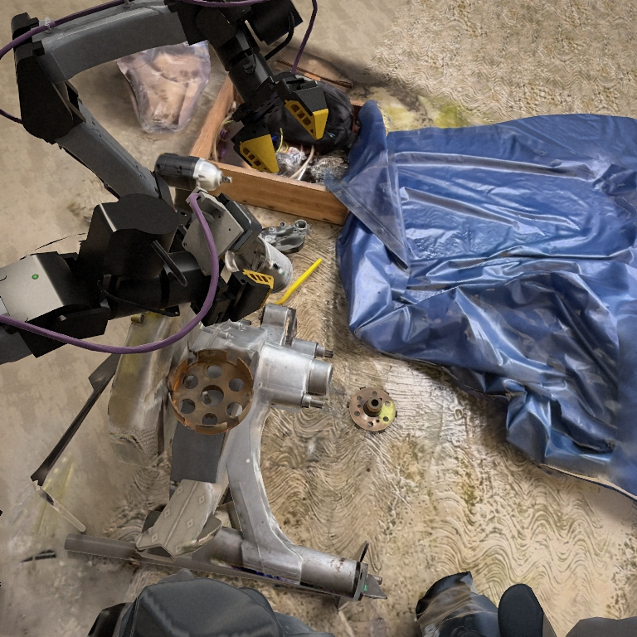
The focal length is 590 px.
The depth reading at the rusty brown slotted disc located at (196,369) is 0.77m.
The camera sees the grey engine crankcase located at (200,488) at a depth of 0.79m.
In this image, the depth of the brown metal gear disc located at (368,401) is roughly 1.18m.
